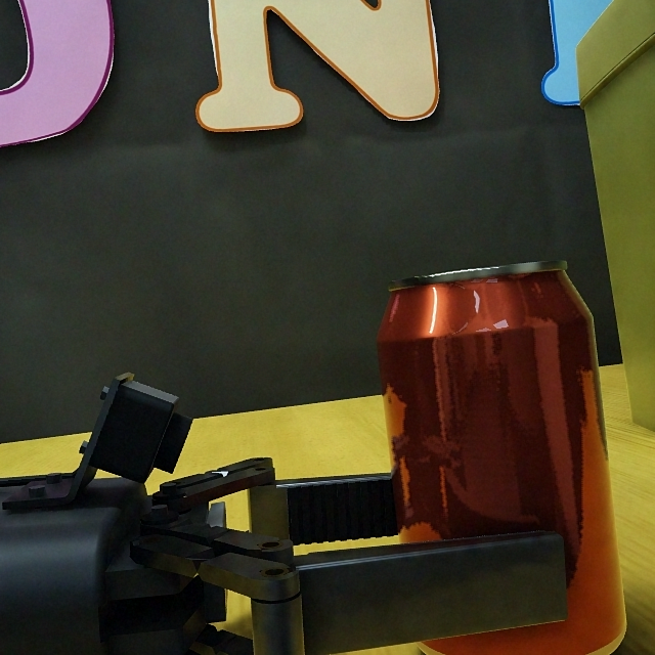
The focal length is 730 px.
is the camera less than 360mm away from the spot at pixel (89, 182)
no

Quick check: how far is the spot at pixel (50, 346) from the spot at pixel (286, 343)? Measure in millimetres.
288mm

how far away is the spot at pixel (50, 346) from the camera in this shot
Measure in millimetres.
897mm

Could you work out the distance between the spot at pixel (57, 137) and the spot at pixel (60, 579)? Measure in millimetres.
793mm

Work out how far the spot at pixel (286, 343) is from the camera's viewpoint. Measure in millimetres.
918mm

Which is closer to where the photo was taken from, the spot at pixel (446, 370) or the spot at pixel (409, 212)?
the spot at pixel (446, 370)

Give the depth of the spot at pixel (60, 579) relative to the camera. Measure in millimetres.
170mm

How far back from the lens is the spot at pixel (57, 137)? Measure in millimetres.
865mm

